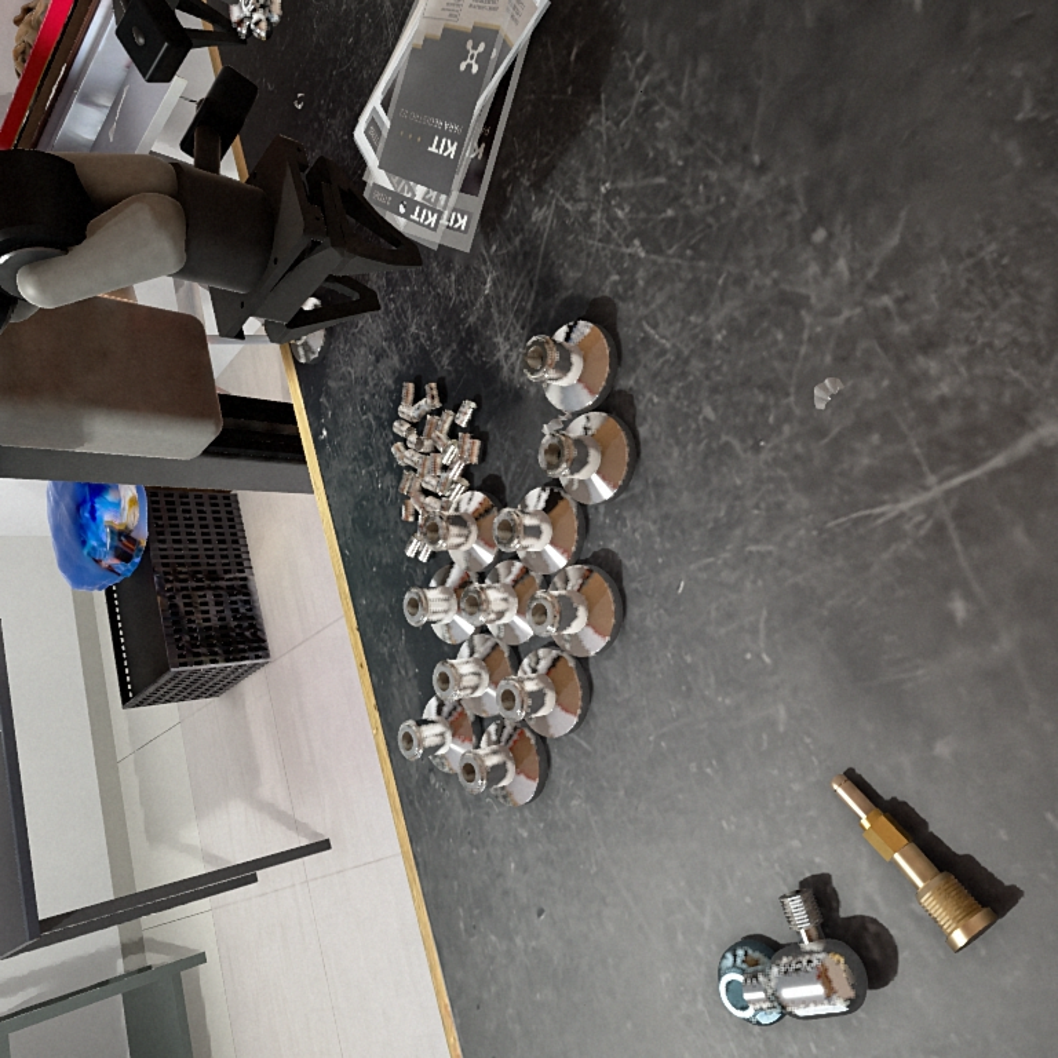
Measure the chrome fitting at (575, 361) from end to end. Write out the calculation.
True span ≈ 5.6 cm
Endpoints: (544, 390), (608, 332)
Span in the image = √((608 − 544)² + (390 − 332)²) = 86 px
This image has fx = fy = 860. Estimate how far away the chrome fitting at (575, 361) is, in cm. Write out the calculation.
Distance from the camera = focal length × true span ÷ span in the image = 860 × 5.6 ÷ 86 = 56.0 cm
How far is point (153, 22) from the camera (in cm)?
57.9
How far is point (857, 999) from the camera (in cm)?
38.9
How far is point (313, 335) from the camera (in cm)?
73.1
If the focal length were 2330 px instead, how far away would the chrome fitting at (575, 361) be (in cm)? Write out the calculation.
Distance from the camera = focal length × true span ÷ span in the image = 2330 × 5.6 ÷ 86 = 151.7 cm
